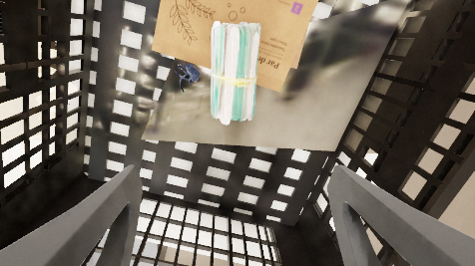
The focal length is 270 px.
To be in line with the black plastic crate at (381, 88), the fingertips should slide 0.207 metres to the right.
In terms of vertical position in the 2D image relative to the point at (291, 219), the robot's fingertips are further up.
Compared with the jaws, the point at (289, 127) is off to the right.
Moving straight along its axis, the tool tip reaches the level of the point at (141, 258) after 0.078 metres.
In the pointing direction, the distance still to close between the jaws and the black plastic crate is 0.246 metres.
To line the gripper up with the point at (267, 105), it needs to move 0.059 metres to the right.
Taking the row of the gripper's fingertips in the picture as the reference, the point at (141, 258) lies below it.
